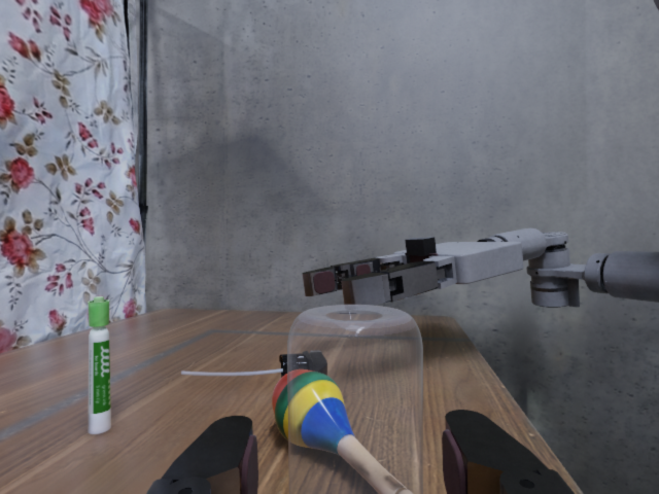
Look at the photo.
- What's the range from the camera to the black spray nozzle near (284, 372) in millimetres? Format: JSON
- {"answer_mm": 448}
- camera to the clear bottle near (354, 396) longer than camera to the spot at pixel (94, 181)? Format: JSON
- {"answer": false}
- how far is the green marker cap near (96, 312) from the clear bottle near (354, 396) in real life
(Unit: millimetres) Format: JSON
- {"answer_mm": 295}
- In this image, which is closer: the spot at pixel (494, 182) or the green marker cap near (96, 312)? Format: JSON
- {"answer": "green marker cap near (96, 312)"}
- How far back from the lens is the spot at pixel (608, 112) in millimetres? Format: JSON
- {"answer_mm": 824}
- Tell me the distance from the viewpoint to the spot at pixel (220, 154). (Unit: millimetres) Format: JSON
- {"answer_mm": 993}
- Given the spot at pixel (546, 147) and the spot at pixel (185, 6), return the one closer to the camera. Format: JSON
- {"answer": "spot at pixel (546, 147)"}
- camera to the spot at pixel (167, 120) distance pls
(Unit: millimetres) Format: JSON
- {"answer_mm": 1023}
